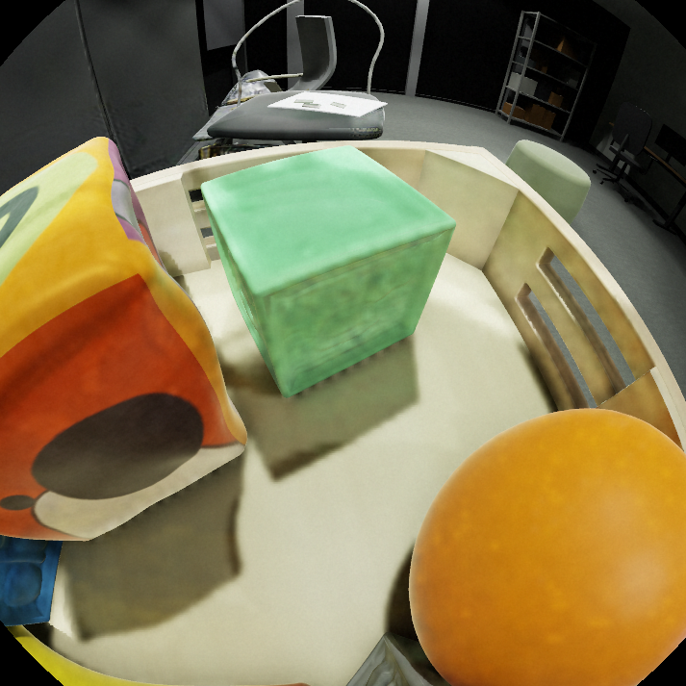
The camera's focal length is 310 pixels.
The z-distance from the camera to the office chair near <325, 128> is 637 millimeters.
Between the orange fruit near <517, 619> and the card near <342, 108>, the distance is 979 millimeters.
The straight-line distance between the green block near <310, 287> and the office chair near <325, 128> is 775 millimeters.
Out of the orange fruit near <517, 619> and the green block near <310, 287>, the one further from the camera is the green block.
